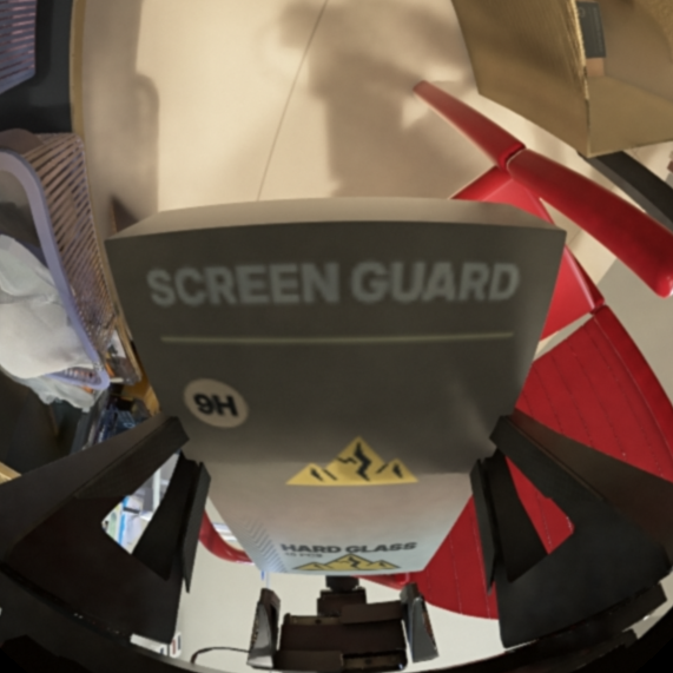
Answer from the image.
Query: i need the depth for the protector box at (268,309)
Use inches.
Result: ~2.4 in
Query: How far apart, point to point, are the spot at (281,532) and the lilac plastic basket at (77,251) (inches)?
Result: ~14.7 in
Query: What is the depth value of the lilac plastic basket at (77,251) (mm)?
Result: ~290 mm
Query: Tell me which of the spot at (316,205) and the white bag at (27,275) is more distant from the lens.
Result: The white bag at (27,275)
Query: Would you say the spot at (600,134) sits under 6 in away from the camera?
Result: No
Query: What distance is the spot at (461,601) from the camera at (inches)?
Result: ~13.1 in
